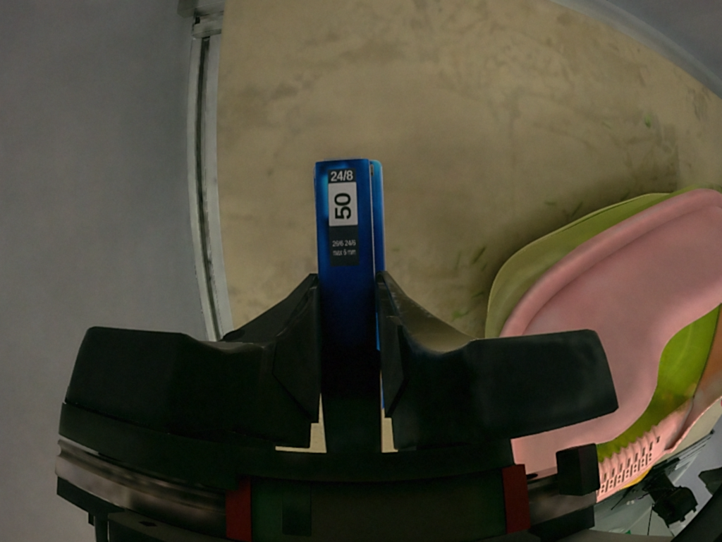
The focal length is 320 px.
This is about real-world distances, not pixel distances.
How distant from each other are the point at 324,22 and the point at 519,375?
244 mm

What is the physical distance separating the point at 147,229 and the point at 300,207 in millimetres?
128

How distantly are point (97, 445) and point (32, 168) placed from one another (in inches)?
6.75

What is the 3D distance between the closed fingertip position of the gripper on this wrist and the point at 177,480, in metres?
0.118

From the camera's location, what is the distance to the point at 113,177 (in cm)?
16.3

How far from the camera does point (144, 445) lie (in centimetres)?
2.5

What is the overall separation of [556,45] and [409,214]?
19.4cm

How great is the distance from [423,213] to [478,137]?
0.234ft

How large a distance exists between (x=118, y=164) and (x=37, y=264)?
0.094 m

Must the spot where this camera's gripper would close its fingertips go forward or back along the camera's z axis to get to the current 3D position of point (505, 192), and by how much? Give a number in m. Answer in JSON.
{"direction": "forward", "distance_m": 0.077}

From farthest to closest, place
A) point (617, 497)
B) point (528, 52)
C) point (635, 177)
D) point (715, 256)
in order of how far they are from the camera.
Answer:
point (617, 497), point (635, 177), point (528, 52), point (715, 256)

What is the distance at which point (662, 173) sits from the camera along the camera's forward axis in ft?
0.668

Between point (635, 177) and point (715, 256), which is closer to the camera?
point (715, 256)

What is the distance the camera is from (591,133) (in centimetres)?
19.8

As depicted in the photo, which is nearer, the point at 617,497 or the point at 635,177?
the point at 635,177

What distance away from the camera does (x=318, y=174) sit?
12.9 centimetres

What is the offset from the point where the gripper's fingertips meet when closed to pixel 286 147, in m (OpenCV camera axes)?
(-0.047, -0.086, 0.068)

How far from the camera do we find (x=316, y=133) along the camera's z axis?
206 mm

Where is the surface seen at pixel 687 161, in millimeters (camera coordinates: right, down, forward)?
(357, -120, 195)

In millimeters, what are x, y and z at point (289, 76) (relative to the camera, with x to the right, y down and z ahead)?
(-51, -138, 192)

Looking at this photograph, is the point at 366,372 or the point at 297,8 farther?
the point at 297,8

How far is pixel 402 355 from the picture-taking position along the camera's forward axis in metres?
0.077

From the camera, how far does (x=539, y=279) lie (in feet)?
0.510

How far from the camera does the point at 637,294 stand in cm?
11.5

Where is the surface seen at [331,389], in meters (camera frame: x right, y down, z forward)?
(-0.013, 0.051, 0.128)

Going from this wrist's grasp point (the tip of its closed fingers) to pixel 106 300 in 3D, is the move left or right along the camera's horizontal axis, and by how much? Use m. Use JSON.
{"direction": "left", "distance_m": 0.167}

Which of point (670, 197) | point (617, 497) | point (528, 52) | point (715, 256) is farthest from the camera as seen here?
point (617, 497)
